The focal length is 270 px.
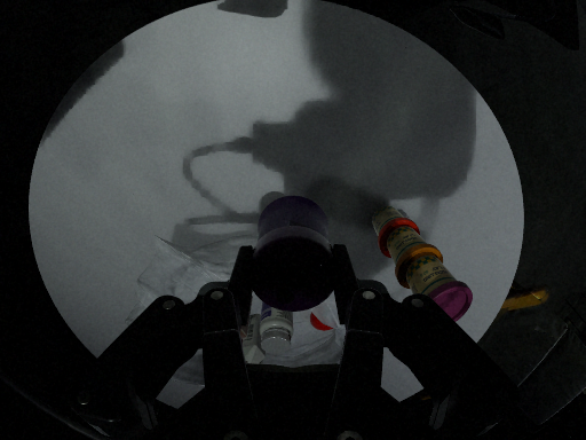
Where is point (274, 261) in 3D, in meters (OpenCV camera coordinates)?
(-0.008, 0.019, 0.118)

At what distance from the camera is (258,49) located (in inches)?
9.54

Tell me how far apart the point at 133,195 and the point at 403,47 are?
0.38 meters

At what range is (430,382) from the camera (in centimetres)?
7.7

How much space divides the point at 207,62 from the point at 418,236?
0.949 feet

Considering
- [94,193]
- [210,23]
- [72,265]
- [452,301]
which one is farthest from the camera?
[72,265]

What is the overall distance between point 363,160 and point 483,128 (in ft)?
0.58

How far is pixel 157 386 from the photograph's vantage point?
0.08 meters

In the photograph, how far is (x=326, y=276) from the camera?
0.12 metres

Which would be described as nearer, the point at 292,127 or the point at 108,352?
the point at 108,352

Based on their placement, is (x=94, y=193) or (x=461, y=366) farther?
(x=94, y=193)

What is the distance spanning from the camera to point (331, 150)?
0.29 metres

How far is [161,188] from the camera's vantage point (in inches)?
12.24

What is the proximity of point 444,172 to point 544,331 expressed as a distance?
0.98m

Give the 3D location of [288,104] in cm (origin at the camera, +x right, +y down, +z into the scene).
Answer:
(-0.4, -12.4, 27.1)

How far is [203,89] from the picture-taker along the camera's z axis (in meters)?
0.26

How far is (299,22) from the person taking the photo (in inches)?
9.01
